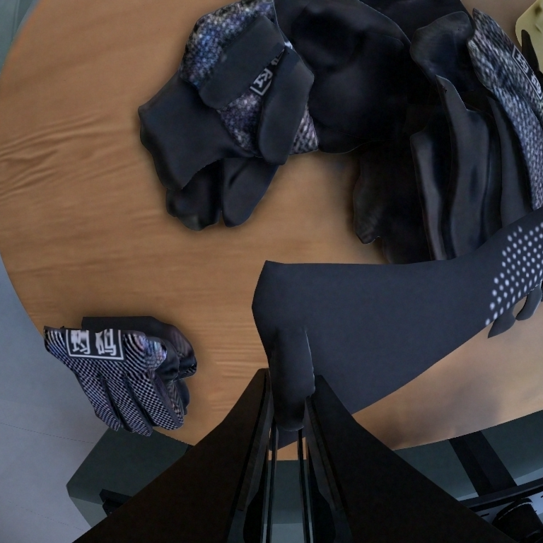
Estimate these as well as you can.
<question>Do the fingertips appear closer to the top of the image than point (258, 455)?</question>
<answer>Yes.</answer>
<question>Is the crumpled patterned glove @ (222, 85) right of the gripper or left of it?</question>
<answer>left</answer>
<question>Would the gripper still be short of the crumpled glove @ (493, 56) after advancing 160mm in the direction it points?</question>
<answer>No.</answer>
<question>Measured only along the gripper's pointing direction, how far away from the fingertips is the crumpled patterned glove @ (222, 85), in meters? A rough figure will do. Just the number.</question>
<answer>0.14</answer>
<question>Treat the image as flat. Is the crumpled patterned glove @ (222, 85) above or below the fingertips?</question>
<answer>Above.</answer>
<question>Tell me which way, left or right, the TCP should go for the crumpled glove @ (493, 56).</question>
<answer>right</answer>
